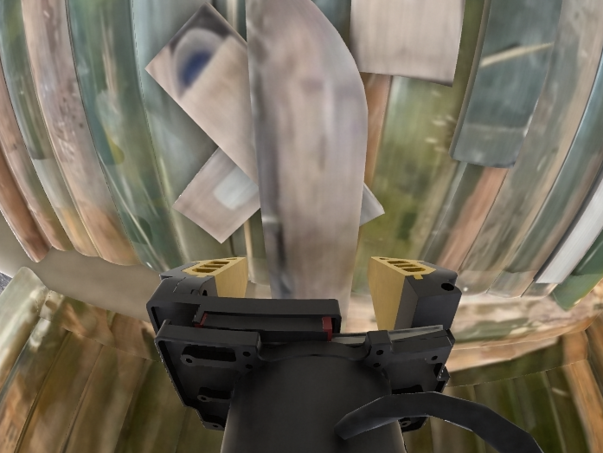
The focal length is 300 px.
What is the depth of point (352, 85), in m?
0.12
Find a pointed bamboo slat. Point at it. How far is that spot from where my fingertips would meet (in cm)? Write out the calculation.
Where the fingertips would meet: at (307, 266), depth ~ 18.3 cm
Pointed bamboo slat: at (293, 154), depth ~ 14.2 cm
Forward = object depth - fingertip depth = 14.2 - 18.3 = -4.1 cm
Right of the fingertips ~ -0.8 cm
Down from the fingertips ~ -6.3 cm
Total distance = sqrt(forward**2 + right**2 + down**2) = sqrt((-4.1)**2 + (-0.8)**2 + (-6.3)**2) = 7.6 cm
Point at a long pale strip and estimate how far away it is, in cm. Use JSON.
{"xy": [596, 217], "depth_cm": 16.3}
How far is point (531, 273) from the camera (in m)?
0.22
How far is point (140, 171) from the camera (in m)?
0.18
